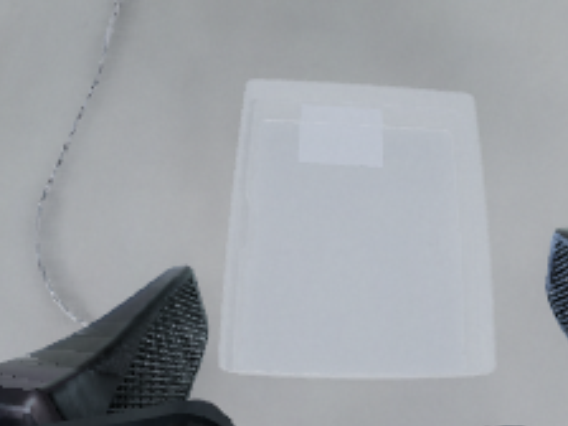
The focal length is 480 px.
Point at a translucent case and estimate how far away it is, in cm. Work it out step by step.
Position in the image: (391, 219)
Endpoints: (228, 226), (486, 235)
Apparent size = √((486 − 228)² + (235 − 226)²) = 258 px
Actual size ≈ 8.9 cm
Depth = focal length × actual size / apparent size = 480 × 8.9 / 258 = 16.6 cm
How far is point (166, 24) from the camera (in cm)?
23.1
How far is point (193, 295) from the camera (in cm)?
12.2
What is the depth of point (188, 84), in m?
0.218
